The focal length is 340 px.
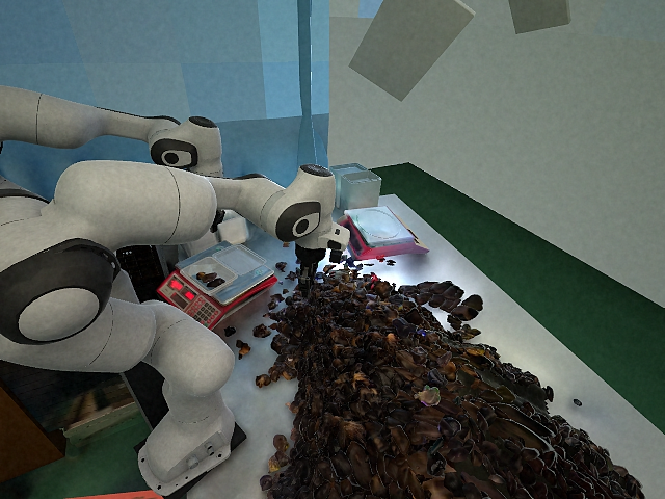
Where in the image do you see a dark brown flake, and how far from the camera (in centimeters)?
[356, 455], 72.3 centimeters

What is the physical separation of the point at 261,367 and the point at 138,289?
60.6cm

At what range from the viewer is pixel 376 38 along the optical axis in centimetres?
169.0

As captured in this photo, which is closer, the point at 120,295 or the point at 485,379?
the point at 485,379

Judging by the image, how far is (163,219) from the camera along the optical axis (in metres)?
0.428

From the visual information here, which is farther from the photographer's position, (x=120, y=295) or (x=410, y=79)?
(x=410, y=79)

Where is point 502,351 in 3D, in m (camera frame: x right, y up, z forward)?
(0.558, -0.336, 1.118)

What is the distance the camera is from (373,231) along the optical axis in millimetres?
1474

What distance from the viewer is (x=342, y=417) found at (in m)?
0.777

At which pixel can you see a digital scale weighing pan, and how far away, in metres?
(254,277), 1.190 metres

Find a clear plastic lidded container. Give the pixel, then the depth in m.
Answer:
(235,255), 1.272 m

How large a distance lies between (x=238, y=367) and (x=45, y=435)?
1083 mm

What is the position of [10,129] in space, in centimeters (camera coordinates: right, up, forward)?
(-65.7, 24.5, 69.5)

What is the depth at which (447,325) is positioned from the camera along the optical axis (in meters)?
1.198

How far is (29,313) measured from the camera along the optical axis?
0.321m

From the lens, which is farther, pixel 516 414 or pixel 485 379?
pixel 485 379

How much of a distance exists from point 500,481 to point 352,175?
135.0cm

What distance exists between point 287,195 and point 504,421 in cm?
69.1

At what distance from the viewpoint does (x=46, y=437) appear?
56.19 inches

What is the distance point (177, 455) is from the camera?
73.9 cm
